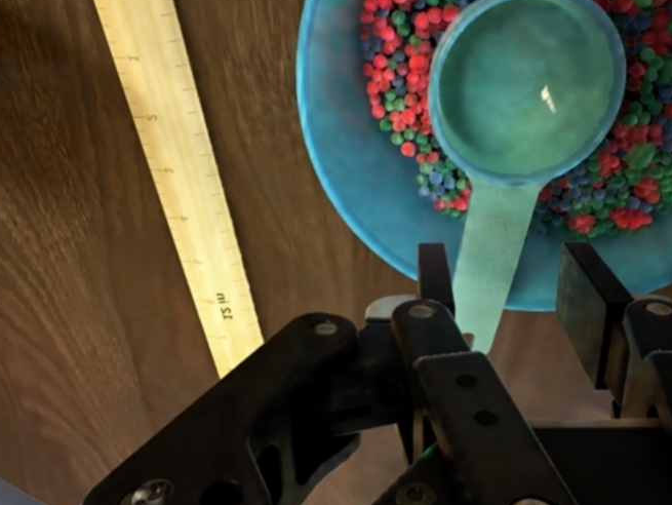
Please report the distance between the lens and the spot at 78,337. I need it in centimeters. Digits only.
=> 35.9
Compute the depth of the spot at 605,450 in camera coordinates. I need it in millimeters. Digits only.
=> 87
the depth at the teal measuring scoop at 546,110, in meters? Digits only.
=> 0.218
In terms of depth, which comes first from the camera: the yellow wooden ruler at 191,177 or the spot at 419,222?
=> spot at 419,222
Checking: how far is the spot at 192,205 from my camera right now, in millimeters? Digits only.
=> 297
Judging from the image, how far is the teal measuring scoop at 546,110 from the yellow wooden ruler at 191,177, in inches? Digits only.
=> 6.2
